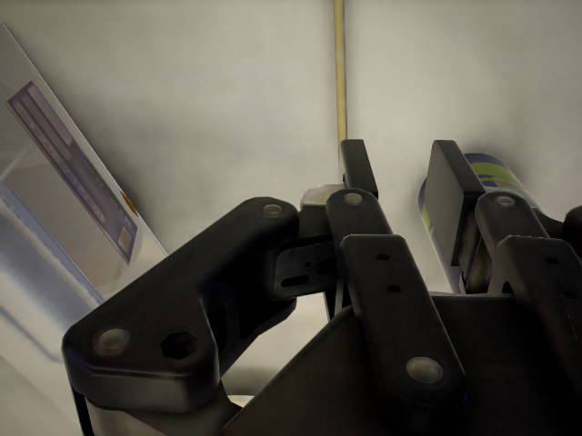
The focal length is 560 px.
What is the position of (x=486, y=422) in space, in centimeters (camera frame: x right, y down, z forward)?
(2.7, 2.8, 7.6)

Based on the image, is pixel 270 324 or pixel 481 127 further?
pixel 481 127

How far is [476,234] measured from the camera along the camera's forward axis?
0.130 meters

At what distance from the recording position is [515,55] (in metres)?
0.259

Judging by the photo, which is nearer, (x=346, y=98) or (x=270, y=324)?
(x=270, y=324)

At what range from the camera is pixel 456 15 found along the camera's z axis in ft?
0.819

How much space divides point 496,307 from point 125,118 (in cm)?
22.0

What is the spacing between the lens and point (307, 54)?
0.845 ft

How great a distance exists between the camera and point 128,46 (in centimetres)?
25.5

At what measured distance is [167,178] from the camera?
28.9 centimetres

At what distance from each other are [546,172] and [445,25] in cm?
9.7

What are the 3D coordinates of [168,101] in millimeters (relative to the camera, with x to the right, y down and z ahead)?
(-59, -56, 268)

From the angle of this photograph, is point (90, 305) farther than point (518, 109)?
No

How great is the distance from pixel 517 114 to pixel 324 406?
0.236m

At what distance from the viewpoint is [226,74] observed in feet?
0.859

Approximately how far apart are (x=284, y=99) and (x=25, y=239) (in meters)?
0.141

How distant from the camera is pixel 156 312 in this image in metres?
0.091
